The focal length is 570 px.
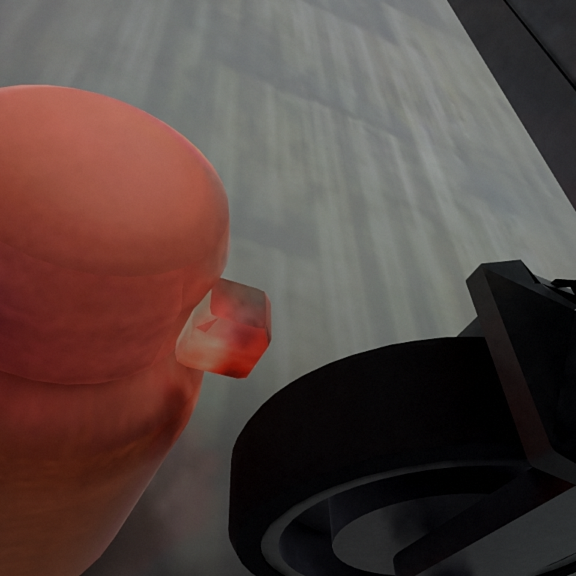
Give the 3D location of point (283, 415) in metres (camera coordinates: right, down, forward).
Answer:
(-0.002, 0.050, 0.222)

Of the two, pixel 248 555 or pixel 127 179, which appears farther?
pixel 248 555

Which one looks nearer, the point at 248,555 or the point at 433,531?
the point at 433,531

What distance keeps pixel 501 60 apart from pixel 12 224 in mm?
111

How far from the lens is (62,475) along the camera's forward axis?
0.17 metres

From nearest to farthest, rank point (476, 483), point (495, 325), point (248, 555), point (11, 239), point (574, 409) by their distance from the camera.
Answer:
point (11, 239) → point (574, 409) → point (495, 325) → point (476, 483) → point (248, 555)

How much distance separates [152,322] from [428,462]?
10.7cm

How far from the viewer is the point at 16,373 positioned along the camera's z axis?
153 mm

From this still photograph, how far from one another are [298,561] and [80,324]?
0.20m

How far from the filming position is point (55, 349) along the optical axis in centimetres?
14.4

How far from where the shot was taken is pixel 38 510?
0.18 metres

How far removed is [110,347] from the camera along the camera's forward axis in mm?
149

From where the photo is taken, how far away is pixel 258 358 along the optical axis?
0.550ft

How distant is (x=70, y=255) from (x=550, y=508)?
0.17 meters

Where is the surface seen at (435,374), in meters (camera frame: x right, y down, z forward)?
(0.052, 0.031, 0.201)

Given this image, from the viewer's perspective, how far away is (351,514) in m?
0.23

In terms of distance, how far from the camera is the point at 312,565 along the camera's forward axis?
0.944ft

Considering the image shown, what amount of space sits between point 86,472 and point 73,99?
111 millimetres

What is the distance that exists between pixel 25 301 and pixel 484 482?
179 millimetres

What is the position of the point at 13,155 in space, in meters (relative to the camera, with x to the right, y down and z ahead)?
(-0.067, -0.032, 0.138)

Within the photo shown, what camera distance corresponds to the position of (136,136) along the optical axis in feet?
0.54

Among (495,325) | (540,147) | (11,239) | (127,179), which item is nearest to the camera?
(540,147)

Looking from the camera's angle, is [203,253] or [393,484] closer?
[203,253]
